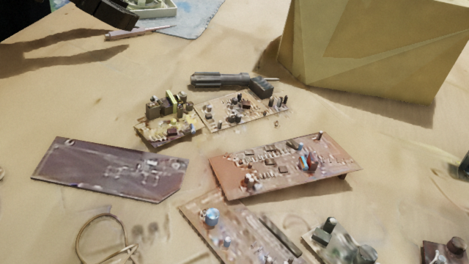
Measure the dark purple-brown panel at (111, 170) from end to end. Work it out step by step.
Actual size ≈ 14.7 cm
Edge pixels: (41, 158), (182, 183)
Apparent size = sqrt((182 - 41)^2 + (183 - 158)^2) = 143 px
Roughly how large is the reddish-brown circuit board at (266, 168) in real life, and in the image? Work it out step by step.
Actual size ≈ 15.4 cm
Edge pixels: (218, 180), (346, 151)
Apparent size = sqrt((346 - 218)^2 + (180 - 151)^2) = 131 px
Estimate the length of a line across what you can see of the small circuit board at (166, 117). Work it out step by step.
Actual size ≈ 7.8 cm
Edge pixels: (139, 132), (193, 104)
Apparent size = sqrt((193 - 139)^2 + (132 - 104)^2) = 61 px
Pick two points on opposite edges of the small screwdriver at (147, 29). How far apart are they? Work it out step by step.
Actual size ≈ 12.0 cm
Edge pixels: (104, 36), (175, 25)
Apparent size = sqrt((175 - 104)^2 + (36 - 25)^2) = 72 px
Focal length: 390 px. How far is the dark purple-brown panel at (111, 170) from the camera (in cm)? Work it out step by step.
Distance from the camera = focal length * actual size / apparent size = 390 * 14.7 / 143 = 40.1 cm
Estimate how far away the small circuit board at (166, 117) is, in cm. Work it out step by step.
Distance from the camera = focal length * actual size / apparent size = 390 * 7.8 / 61 = 49.9 cm
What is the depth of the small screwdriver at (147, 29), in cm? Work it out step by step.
Distance from the camera = focal length * actual size / apparent size = 390 * 12.0 / 72 = 65.0 cm
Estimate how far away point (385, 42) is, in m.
0.54
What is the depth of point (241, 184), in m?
0.41
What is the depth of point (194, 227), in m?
0.37
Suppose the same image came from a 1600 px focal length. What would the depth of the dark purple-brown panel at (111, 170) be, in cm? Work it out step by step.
Distance from the camera = focal length * actual size / apparent size = 1600 * 14.7 / 143 = 164.5 cm
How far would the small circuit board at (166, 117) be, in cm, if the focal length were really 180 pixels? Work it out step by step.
Distance from the camera = focal length * actual size / apparent size = 180 * 7.8 / 61 = 23.0 cm
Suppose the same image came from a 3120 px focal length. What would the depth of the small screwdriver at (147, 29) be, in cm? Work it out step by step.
Distance from the camera = focal length * actual size / apparent size = 3120 * 12.0 / 72 = 520.0 cm
